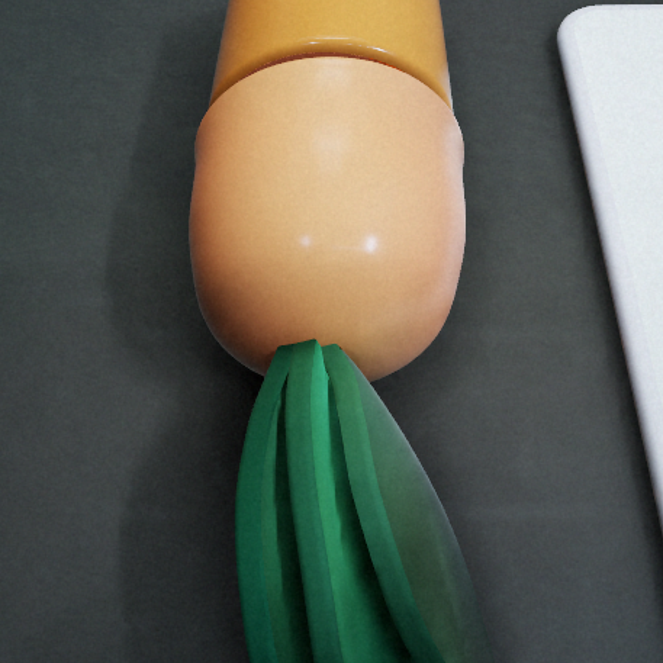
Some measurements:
From the camera, how far is the point at x=473, y=116? Don't use digits.
Answer:
One hundred seventy-two millimetres
How far is the point at x=425, y=636 from the point at x=473, y=116? Don't use digits.
Answer:
One hundred five millimetres
Report the depth value at the point at x=87, y=96. Don't use digits.
Answer:
One hundred seventy-six millimetres
The point at x=414, y=139 vs the point at x=425, y=636: is the first one farther from the camera?
Answer:
Yes
Quick sanity check: the point at x=367, y=293 more than 280 millimetres out from the camera?
Answer:
No
